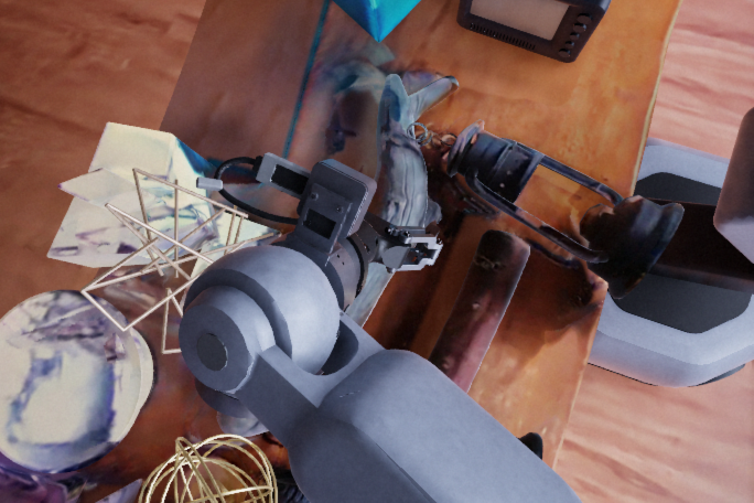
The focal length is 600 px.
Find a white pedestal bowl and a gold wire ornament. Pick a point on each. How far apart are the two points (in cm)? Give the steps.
White pedestal bowl: pixel (53, 349), depth ≈ 82.0 cm
Gold wire ornament: pixel (225, 474), depth ≈ 83.6 cm
Offset across the image ≈ 29.1 cm
Depth offset = 83.6 - 82.0 = 1.6 cm
Total distance = sqrt(offset across the image^2 + depth offset^2) = sqrt(29.1^2 + 1.6^2) = 29.1 cm
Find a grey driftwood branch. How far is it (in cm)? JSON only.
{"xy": [401, 182], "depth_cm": 79.4}
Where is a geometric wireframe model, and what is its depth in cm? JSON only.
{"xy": [236, 238], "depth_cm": 81.9}
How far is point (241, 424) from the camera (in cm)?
78.4
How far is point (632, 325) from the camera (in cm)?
124.7
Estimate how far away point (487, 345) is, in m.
0.798
